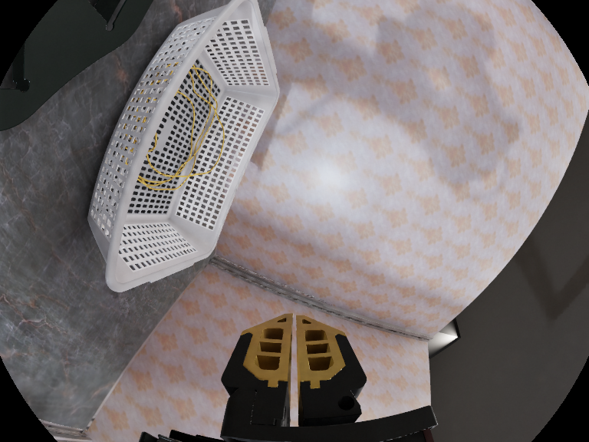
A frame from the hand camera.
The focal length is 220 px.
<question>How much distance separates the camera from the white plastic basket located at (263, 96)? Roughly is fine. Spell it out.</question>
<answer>thirty-eight centimetres</answer>
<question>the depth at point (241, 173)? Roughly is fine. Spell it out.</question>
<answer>forty centimetres</answer>
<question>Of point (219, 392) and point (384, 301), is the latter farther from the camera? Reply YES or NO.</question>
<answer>YES</answer>
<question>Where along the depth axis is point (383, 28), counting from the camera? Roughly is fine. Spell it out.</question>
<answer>thirty-two centimetres</answer>
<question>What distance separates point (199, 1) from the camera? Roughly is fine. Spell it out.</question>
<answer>eighteen centimetres</answer>
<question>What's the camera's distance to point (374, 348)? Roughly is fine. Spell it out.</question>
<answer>sixty-seven centimetres</answer>
